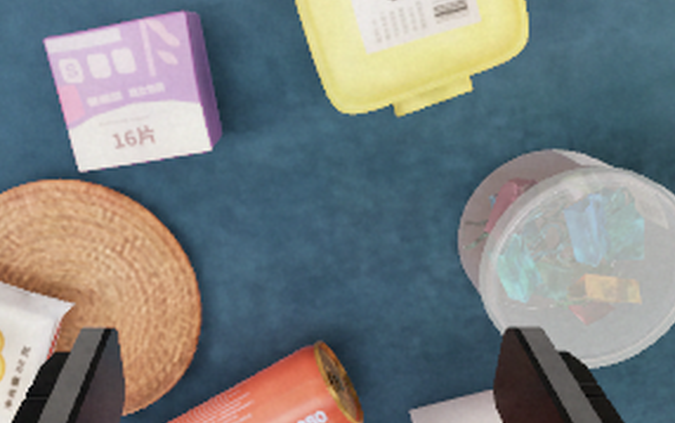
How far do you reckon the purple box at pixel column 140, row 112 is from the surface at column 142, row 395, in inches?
7.3

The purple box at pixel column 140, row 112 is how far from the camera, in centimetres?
31.2

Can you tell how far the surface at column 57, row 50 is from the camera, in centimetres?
30.2

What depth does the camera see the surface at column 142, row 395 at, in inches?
15.5

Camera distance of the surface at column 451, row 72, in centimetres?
28.8

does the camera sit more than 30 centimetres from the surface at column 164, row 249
Yes

